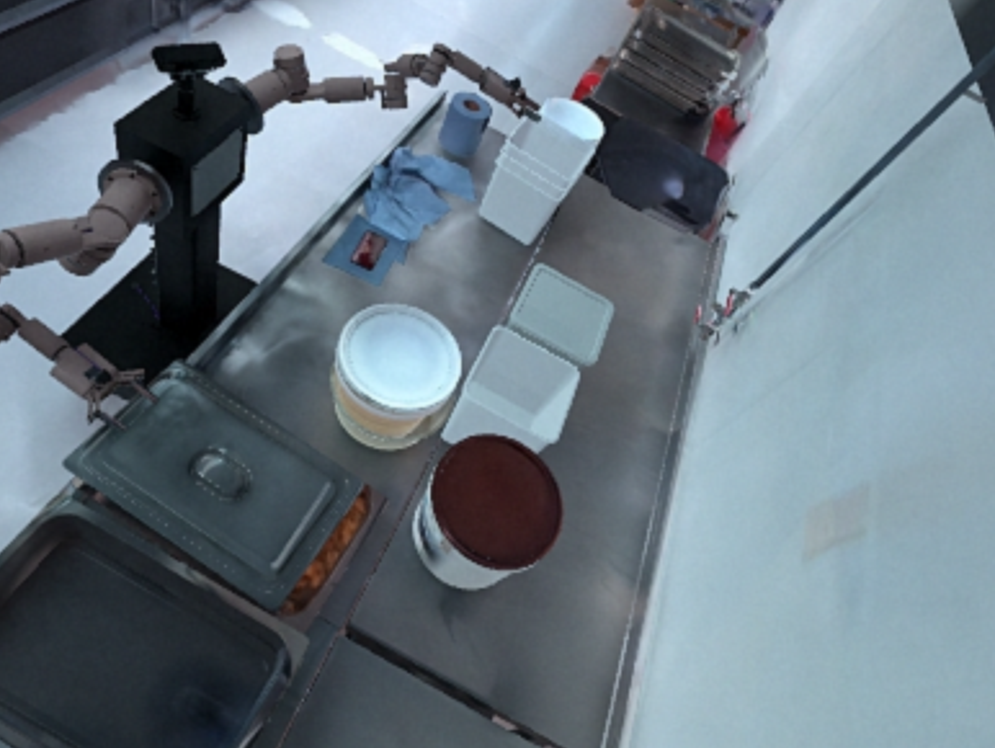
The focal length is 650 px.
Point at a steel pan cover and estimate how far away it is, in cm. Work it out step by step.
Position in the image: (248, 478)
Opposite edges: (121, 409), (321, 549)
Span in pixels = sqrt((321 - 121)^2 + (549 - 409)^2) = 244 px
Real span: about 50.9 cm
Depth = focal length * real span / span in pixels = 650 * 50.9 / 244 = 135.6 cm
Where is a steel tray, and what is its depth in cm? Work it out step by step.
Position in the image: (256, 643)
Opposite edges: (181, 593), (275, 655)
Span in pixels = sqrt((275 - 181)^2 + (655 - 593)^2) = 113 px
Real span: about 20.9 cm
Depth = focal length * real span / span in pixels = 650 * 20.9 / 113 = 120.2 cm
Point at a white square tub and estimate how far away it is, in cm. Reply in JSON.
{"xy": [537, 383], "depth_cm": 167.0}
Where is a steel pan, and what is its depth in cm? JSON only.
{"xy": [86, 625], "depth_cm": 115.9}
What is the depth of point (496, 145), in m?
2.433
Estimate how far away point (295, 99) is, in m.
1.939
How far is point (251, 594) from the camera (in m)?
1.229
